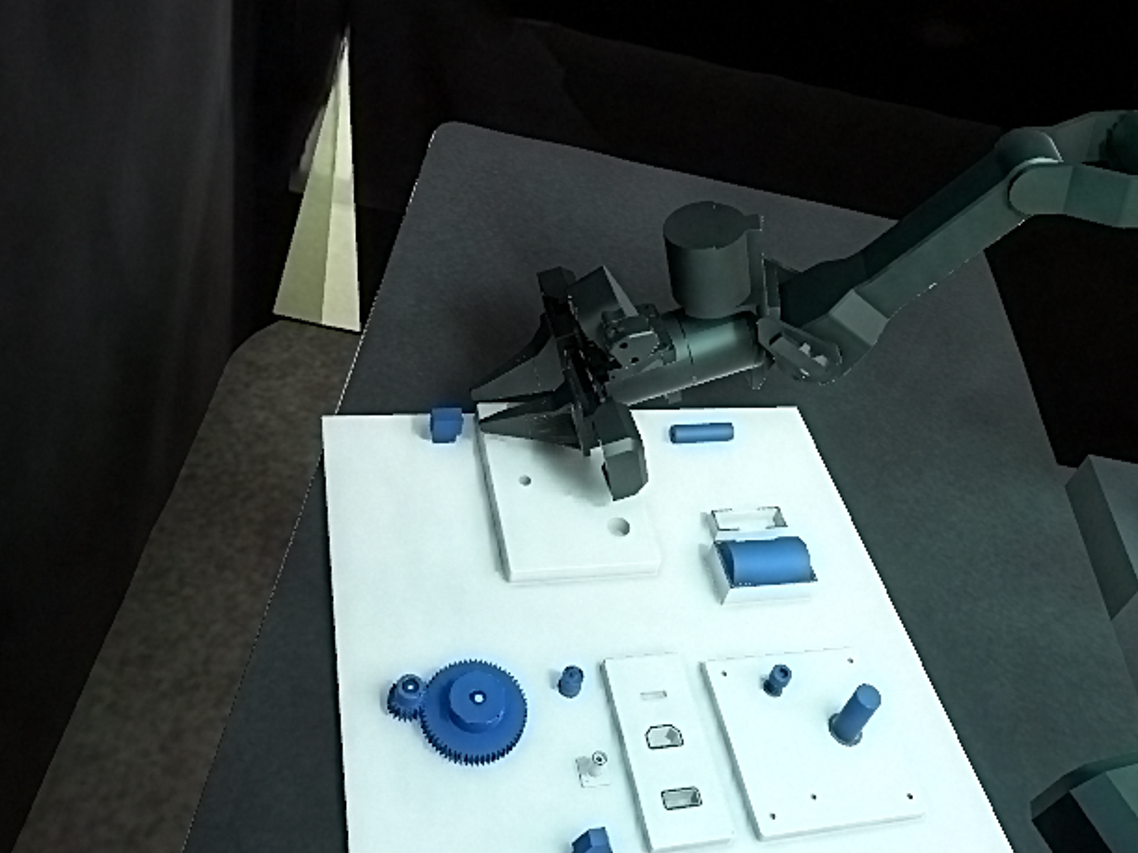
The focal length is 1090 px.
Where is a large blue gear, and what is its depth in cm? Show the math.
Position in the image: (446, 690)
Opposite edges: (423, 704), (526, 721)
Span in pixels = sqrt((526 - 423)^2 + (721 - 704)^2) = 104 px
Physical span ≈ 6.1 cm
Distance = focal length * physical span / span in pixels = 1090 * 6.1 / 104 = 63.9 cm
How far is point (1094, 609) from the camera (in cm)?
81.6
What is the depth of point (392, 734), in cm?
62.3
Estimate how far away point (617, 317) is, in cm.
72.1
